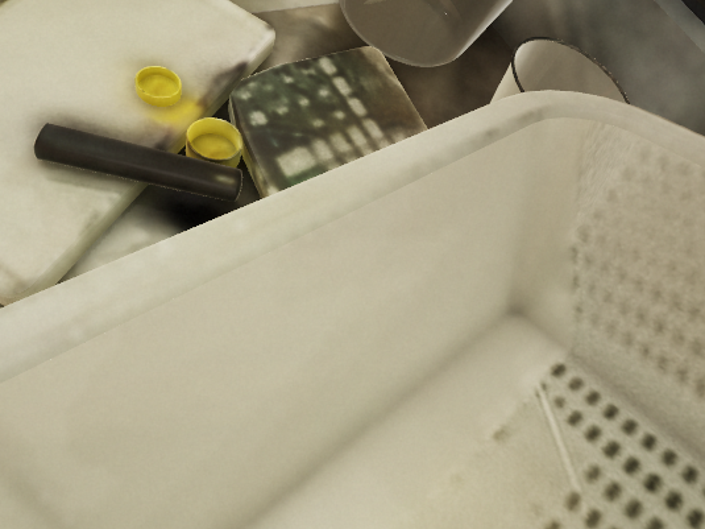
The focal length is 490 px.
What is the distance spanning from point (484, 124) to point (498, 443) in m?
0.173

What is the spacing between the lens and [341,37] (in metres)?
0.423

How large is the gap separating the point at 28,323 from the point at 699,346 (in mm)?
310

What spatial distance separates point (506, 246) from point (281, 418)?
169 mm

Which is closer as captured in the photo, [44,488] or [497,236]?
[44,488]

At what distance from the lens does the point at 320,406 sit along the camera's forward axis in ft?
0.779

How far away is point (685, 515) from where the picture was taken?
0.252 m

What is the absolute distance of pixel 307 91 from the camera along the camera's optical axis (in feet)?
1.135

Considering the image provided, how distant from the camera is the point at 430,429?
0.898ft

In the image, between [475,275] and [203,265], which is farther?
[475,275]

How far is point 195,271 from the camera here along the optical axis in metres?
0.159

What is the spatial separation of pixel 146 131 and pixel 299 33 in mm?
177

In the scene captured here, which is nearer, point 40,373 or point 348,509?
point 40,373

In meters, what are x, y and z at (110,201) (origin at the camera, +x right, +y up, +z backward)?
(-0.135, 0.035, -0.273)

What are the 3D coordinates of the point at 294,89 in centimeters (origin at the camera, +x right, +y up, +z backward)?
(-4.1, 12.5, -34.5)

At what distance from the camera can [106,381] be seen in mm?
153

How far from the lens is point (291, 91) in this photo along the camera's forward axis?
34.4 cm
